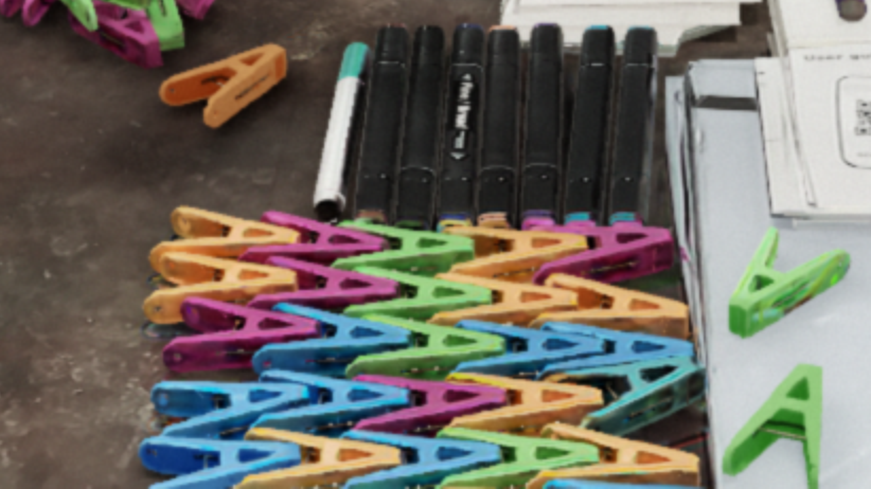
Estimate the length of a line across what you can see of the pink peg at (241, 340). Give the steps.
True size ≈ 2.3 cm
Edge pixels: (237, 368), (248, 307)
Size in the image = √((248 - 237)² + (368 - 307)²) = 62 px
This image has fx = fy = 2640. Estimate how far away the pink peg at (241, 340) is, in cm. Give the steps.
Distance from the camera = focal length × true size / size in the image = 2640 × 2.3 / 62 = 97.9 cm
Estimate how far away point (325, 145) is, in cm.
106.4
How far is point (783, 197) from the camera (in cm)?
98.5
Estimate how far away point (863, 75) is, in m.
1.05
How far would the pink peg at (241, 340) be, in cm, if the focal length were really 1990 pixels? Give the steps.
Distance from the camera = focal length × true size / size in the image = 1990 × 2.3 / 62 = 73.8 cm
